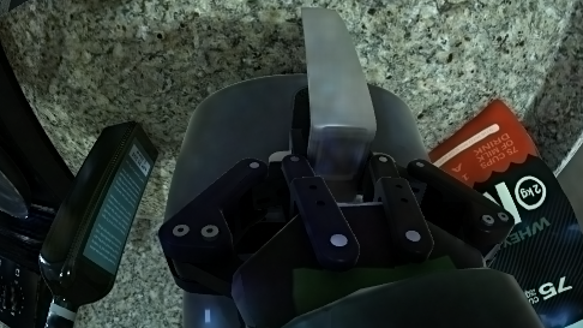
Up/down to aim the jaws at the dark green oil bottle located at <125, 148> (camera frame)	Down
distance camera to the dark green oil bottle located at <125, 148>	30.6 cm
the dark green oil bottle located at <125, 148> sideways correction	Left 21.7 cm
